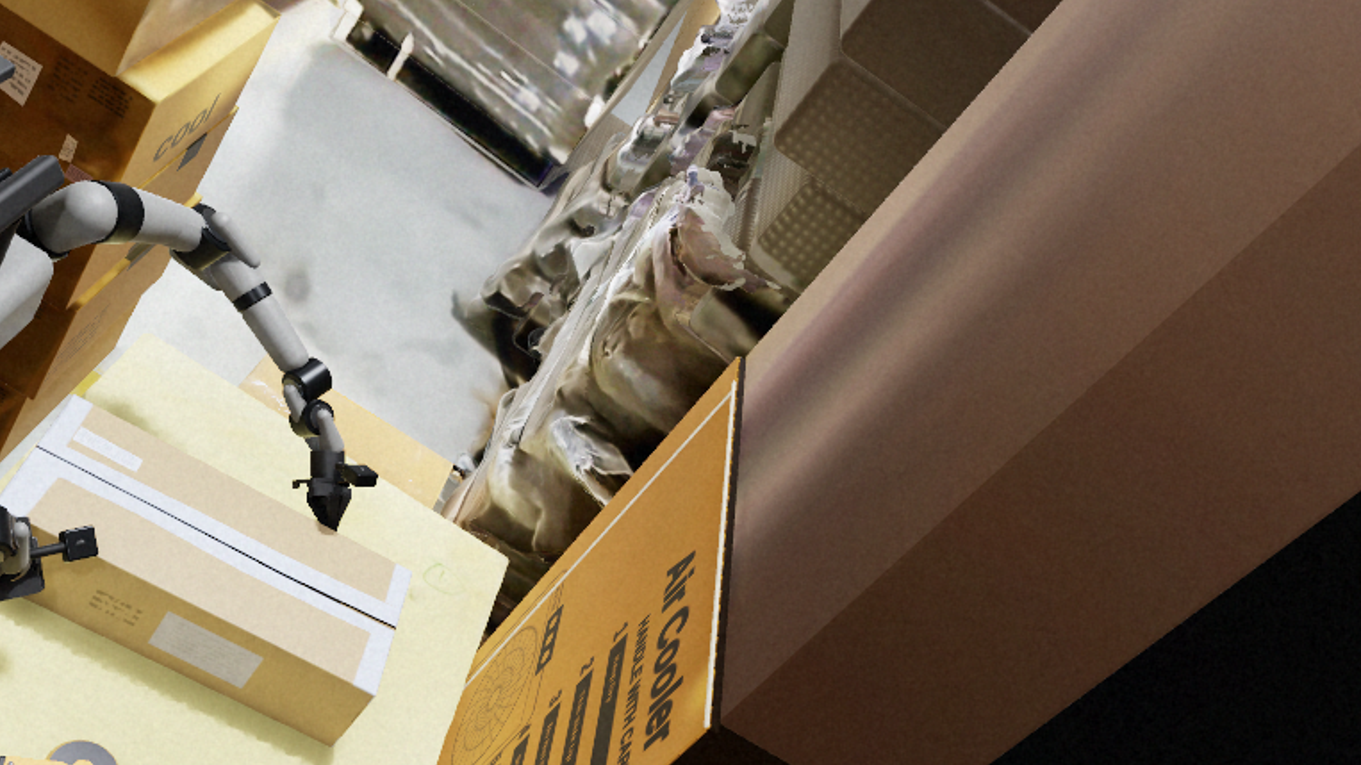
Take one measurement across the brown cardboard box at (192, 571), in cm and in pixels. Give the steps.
Physical span ≈ 59.4 cm
Edges: (12, 477), (383, 671)
Apparent span = √((383 − 12)² + (671 − 477)²) = 419 px
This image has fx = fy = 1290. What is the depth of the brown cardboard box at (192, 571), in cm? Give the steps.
Distance = focal length × physical span / apparent span = 1290 × 59.4 / 419 = 182.9 cm
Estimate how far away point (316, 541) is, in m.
2.02
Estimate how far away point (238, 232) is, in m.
2.02
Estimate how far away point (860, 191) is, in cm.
212.3
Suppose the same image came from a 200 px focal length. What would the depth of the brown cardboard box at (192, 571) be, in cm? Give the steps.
Distance = focal length × physical span / apparent span = 200 × 59.4 / 419 = 28.4 cm
